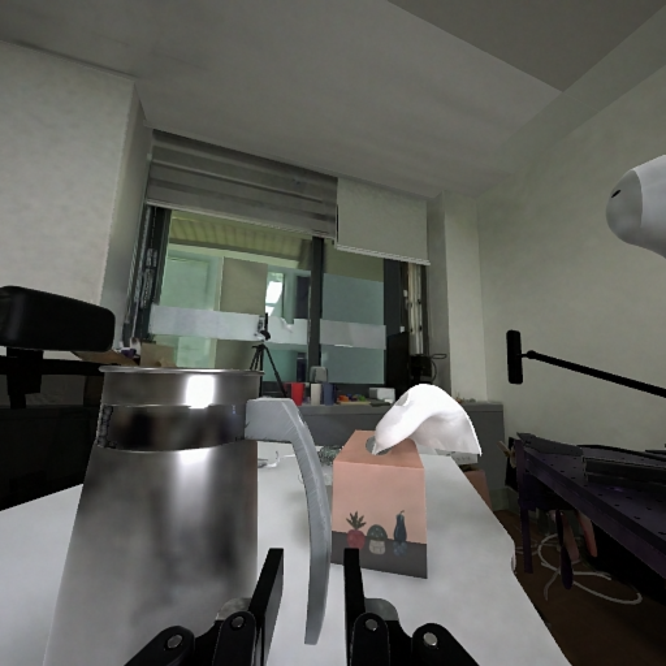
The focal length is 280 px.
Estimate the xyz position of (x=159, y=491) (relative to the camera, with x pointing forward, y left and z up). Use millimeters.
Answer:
(119, 73, -67)

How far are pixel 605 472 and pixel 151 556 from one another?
55.2 centimetres

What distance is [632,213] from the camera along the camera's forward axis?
342mm

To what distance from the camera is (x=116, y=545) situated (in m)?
0.113

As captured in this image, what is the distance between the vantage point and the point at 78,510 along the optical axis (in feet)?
0.410

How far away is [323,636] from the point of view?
0.251 m

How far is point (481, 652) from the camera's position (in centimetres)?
24.0

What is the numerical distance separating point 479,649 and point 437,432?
0.762ft

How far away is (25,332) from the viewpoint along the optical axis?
595mm

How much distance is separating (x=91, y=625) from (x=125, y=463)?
0.057m

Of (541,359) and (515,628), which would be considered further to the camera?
(541,359)

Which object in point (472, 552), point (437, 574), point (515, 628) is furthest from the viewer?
point (472, 552)

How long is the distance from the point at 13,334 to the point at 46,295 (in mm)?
109

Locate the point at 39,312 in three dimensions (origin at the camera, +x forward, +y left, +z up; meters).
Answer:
(0.623, 0.649, 0.045)

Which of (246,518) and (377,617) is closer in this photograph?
(377,617)

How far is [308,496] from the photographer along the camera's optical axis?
0.143 meters

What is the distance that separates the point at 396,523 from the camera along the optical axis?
13.45 inches

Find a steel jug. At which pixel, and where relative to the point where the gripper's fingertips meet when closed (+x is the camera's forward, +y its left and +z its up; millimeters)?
(143,571), offset (-26, 66, 21)
